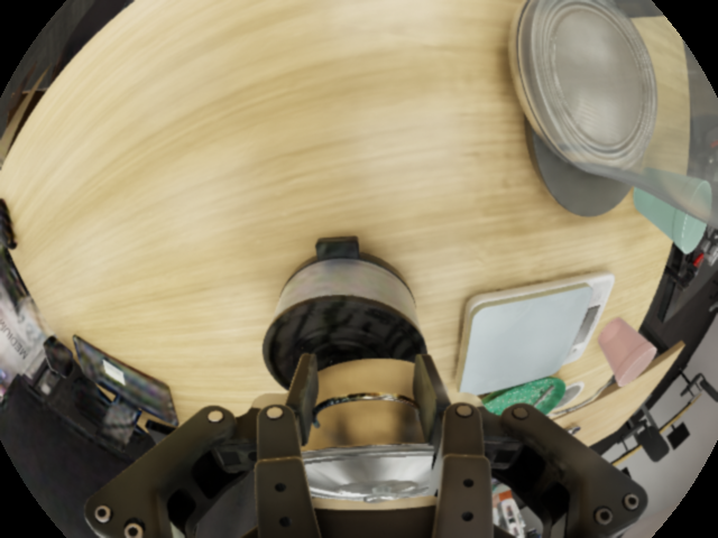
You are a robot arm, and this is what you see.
point-to-point distance the pink cup at pixel column 615, row 334–the white kitchen scale at pixel column 493, row 336 = 23.1 cm
distant one of the point at column 298, row 158, the pink cup at pixel column 615, row 334 = The pink cup at pixel column 615, row 334
the point at column 452, row 99 or the white kitchen scale at pixel column 493, row 336 farther away = The white kitchen scale at pixel column 493, row 336
the point at column 239, row 377 distance from lens = 31.5 cm
camera-to-point at column 479, row 219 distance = 20.8 cm
the point at column 452, row 99 ↔ the point at column 479, row 219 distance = 9.8 cm
the point at column 540, row 198 ↔ the point at column 239, row 377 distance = 39.0 cm
closer one (the point at column 540, row 198, the point at column 644, row 328) = The point at column 540, row 198
